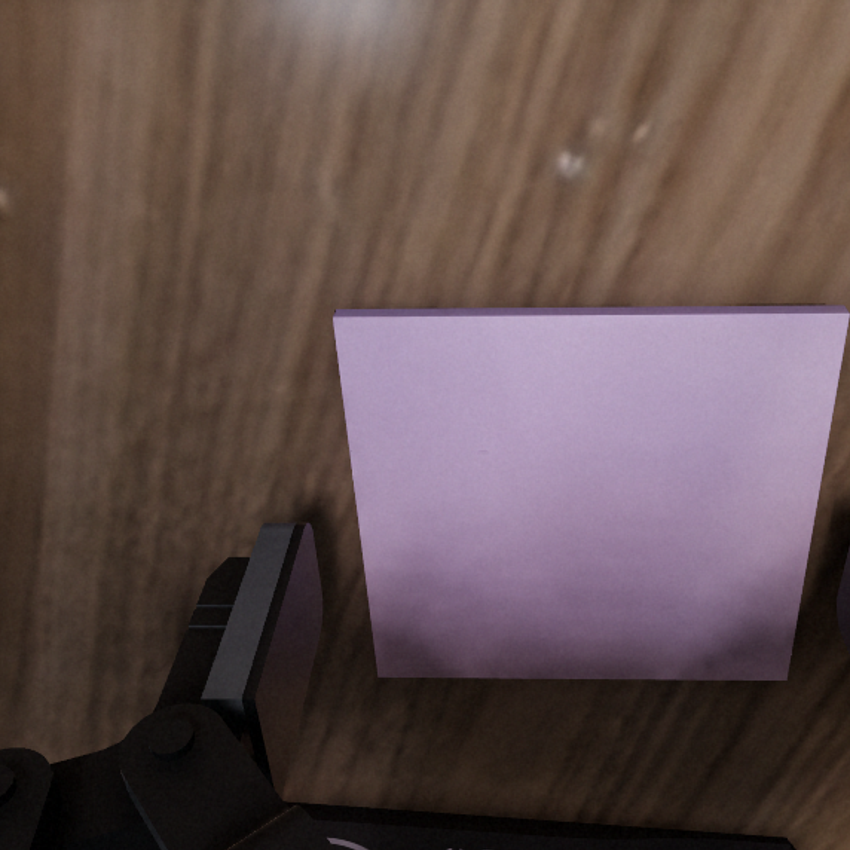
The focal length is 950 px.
the point at <320, 23> left/right of gripper:
left
TCP-closest the point at <0, 639> or the point at <39, 262>:
point at <39, 262>
